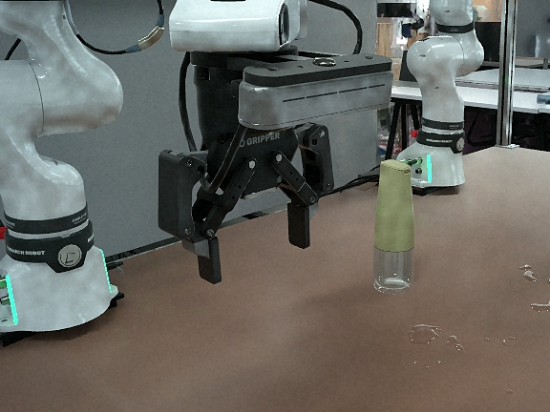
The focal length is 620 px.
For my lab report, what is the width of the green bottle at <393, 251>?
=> 2.7 inches
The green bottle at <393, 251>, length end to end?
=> 9.3 inches
